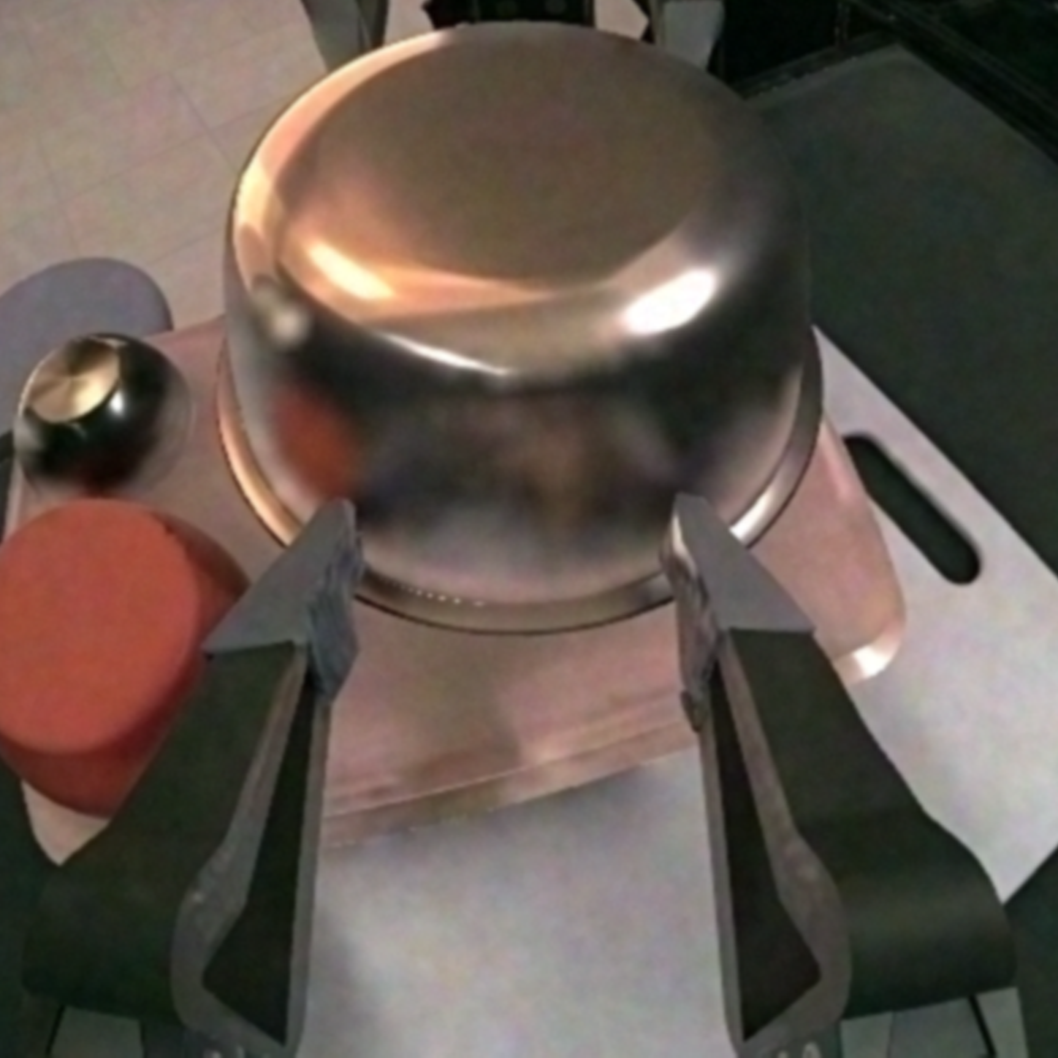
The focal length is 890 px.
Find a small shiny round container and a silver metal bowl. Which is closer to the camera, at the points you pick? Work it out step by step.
Small shiny round container: pixel (107, 416), depth ≈ 19.4 cm
Silver metal bowl: pixel (394, 302), depth ≈ 11.5 cm
Comparison: 11.5 < 19.4
Closer to the camera: silver metal bowl
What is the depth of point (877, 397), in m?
0.36
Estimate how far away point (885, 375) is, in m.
0.38
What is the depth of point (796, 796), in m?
0.08
